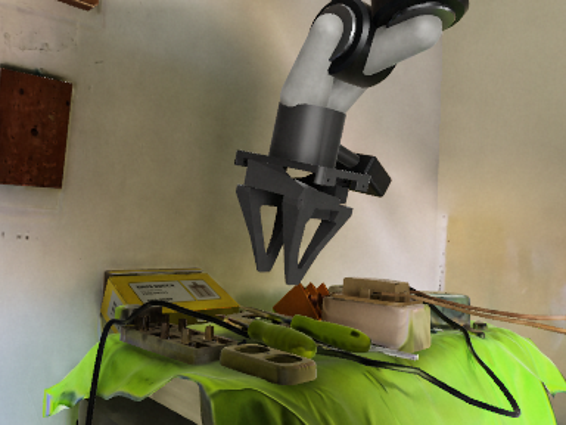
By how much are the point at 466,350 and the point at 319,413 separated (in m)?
0.271

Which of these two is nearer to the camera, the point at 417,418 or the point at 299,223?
the point at 299,223

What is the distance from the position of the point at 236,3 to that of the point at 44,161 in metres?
0.421

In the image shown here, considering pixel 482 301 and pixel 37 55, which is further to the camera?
pixel 482 301

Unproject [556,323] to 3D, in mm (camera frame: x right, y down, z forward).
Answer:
(577, 236, 1094)

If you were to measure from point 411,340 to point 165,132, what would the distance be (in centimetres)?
44.7

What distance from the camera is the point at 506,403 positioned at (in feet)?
1.957

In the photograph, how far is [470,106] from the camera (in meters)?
1.238

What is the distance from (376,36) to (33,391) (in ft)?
1.874

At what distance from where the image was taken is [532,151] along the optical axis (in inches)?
44.96

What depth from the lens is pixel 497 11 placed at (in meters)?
1.208

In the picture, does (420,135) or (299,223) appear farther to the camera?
(420,135)

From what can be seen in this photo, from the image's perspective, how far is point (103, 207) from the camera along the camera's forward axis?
667 millimetres

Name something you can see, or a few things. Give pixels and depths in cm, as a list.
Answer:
- brown wooden block (28,115): 58.1 cm
- black cord (319,351): 50.2 cm
- cream double socket cover plate (291,366): 39.6 cm

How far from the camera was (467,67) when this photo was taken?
124.8 cm

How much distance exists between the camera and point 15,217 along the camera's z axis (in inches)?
23.16

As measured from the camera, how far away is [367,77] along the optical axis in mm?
386

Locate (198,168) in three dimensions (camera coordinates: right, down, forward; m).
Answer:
(-0.134, -0.068, 0.774)
